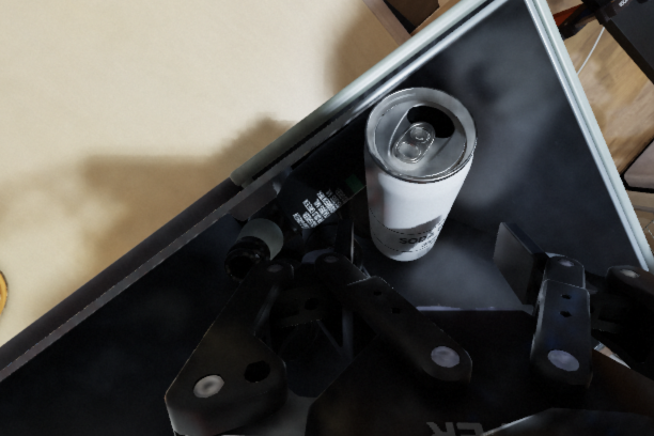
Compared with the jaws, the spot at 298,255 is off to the left.
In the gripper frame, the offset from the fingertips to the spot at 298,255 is 9.9 cm left, 9.8 cm down and 15.3 cm forward.
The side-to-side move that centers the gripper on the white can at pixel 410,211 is 0.5 cm left.
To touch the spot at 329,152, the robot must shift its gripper 6.0 cm left, 1.2 cm up and 13.6 cm forward.
